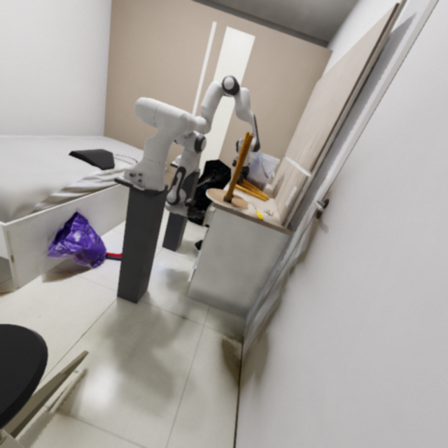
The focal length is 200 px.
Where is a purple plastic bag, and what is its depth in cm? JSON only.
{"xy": [78, 242], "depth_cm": 129.5}
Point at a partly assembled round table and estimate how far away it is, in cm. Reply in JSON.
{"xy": [214, 196], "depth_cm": 120.4}
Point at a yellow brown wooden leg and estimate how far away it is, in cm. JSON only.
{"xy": [246, 150], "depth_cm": 101.1}
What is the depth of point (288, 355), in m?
0.71
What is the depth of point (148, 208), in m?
1.00
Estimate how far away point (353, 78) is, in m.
0.90
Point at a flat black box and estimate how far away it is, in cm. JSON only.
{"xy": [101, 157], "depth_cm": 171.5}
